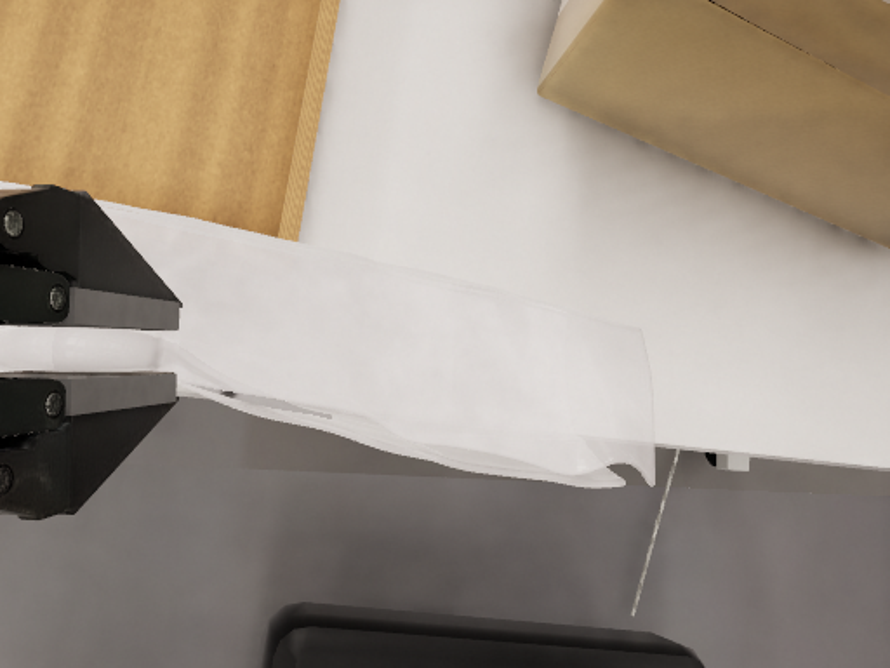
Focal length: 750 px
Seen from my wrist camera, is the wooden tray at (303, 152) above or below my line, and how far (cm)?
up by 8.3 centimetres
The wooden tray at (303, 152): how far in front of the fingers, along the direction the hand points (cm)?
14.9 centimetres
